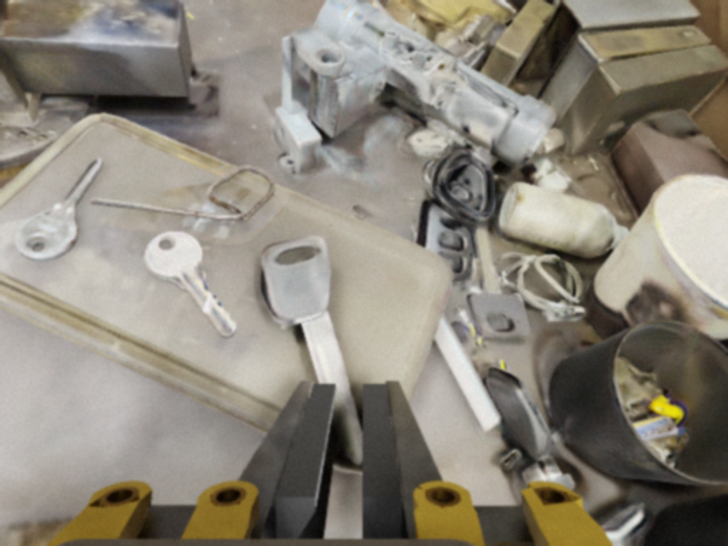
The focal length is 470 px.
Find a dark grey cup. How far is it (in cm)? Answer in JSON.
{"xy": [609, 438], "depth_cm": 19.5}
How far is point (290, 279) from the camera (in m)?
0.176
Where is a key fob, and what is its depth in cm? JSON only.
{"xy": [428, 226], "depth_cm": 26.9}
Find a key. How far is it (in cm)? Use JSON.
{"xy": [299, 303], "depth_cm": 17.2}
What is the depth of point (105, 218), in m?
0.201
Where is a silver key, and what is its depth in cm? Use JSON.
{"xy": [39, 232], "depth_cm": 19.0}
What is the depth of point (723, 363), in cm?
20.8
